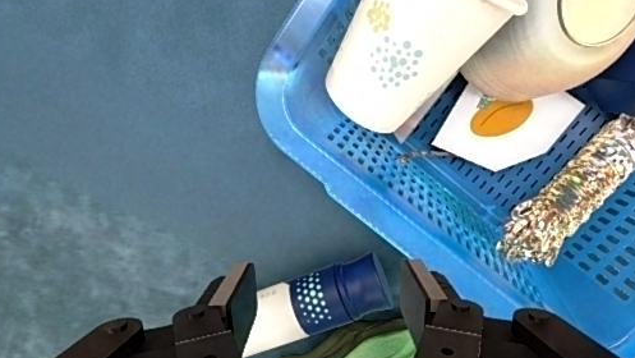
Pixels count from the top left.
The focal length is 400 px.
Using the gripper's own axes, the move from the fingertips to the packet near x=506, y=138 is 12.9 centimeters right, 4.5 centimeters up and 15.1 centimeters forward.
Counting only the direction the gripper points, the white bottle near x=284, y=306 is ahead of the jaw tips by 14.0 centimeters.
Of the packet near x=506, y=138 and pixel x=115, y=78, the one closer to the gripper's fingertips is the packet near x=506, y=138.
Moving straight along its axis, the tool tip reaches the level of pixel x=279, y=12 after 19.0 centimeters.
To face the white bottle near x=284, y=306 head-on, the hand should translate 3.4 centimeters left and 8.1 centimeters down.
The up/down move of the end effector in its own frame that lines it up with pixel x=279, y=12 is 13.3 centimeters up.
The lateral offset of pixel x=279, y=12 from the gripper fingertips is 3.5 centimeters left.
